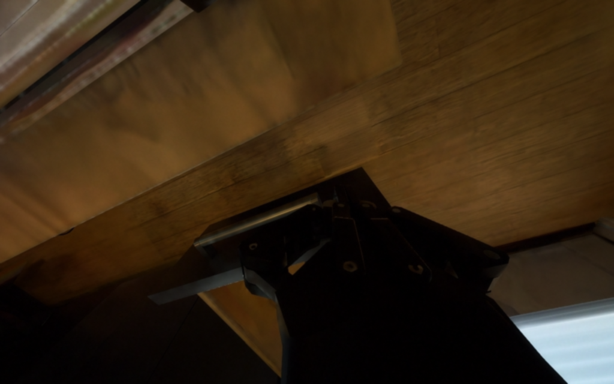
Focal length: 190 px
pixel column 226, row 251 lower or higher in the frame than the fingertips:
Lower
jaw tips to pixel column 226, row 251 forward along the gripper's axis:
3 cm
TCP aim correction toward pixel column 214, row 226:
Left 21 cm; down 13 cm
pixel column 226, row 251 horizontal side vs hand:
Left
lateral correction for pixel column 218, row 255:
Left
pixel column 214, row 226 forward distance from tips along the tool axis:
13 cm
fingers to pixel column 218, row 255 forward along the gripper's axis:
3 cm
